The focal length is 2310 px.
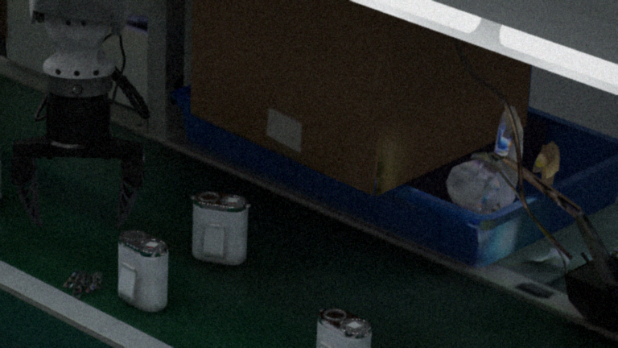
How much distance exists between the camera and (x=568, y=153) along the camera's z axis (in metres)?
3.114

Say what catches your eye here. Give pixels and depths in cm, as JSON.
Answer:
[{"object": "thin curved cable", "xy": [520, 168], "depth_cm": 273.6}]

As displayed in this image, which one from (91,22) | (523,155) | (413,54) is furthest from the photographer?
(523,155)

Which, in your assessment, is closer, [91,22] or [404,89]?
[91,22]

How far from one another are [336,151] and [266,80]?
0.139 meters

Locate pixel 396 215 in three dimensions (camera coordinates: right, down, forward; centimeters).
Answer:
(11.1, 5.3, 294.2)

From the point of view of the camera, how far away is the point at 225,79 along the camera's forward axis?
300.7 centimetres

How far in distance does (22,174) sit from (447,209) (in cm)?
54.0

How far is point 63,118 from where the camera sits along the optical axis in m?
2.630

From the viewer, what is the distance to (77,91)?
102.86 inches

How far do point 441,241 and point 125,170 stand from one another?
457 mm

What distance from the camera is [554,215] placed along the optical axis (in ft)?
9.710

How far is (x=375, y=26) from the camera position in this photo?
2.788 meters

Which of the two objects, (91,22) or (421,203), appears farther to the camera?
(421,203)

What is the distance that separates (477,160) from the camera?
9.424 ft

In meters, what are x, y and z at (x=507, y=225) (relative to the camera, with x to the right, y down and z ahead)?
(0.248, 0.065, 2.881)

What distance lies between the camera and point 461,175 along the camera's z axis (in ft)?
9.447

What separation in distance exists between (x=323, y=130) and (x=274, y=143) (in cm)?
9.5
